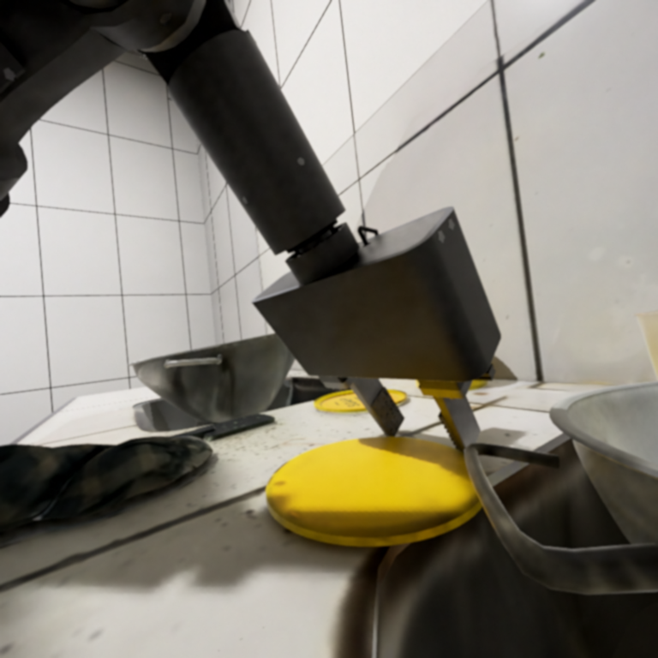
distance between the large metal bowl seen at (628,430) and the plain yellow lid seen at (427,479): 15.7 cm
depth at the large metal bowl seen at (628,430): 21.6 cm
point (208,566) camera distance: 13.3 cm
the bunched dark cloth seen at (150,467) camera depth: 21.0 cm
